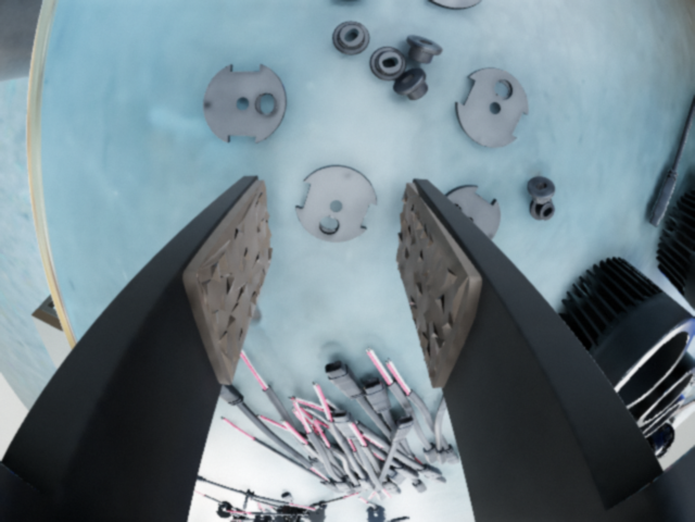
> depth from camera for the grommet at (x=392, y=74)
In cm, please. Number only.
6.9
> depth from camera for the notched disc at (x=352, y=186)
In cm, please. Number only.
8.7
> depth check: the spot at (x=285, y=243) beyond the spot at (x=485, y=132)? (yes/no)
Yes.
